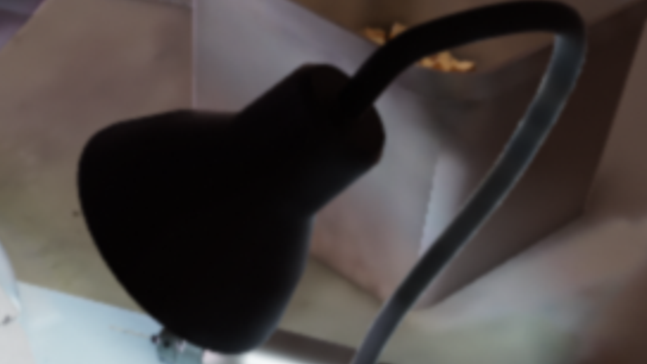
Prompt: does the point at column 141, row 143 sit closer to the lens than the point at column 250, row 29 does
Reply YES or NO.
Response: YES

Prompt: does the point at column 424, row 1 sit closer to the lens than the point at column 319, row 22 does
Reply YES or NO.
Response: NO

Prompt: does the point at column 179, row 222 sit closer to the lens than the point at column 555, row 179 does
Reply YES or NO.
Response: YES

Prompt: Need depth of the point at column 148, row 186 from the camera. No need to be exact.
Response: 47 cm

